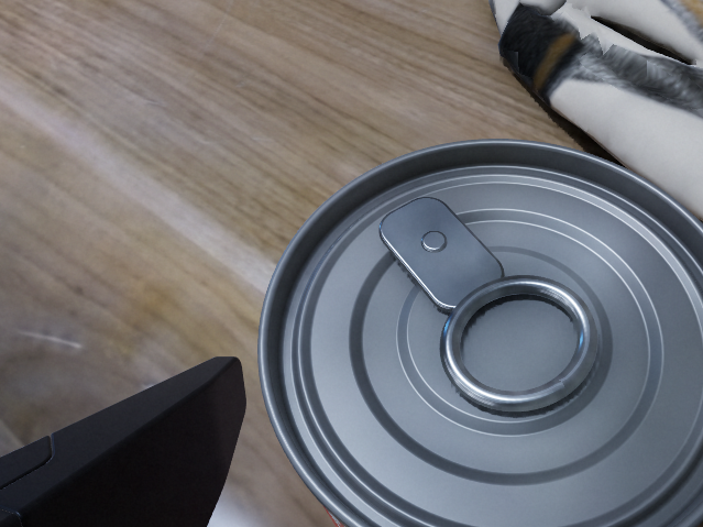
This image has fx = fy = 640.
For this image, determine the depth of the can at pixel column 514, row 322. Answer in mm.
roughly 88 mm
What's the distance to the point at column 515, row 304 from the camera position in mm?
roughly 90 mm
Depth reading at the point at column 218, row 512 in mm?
roughly 176 mm
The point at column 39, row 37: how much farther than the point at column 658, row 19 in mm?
roughly 80 mm
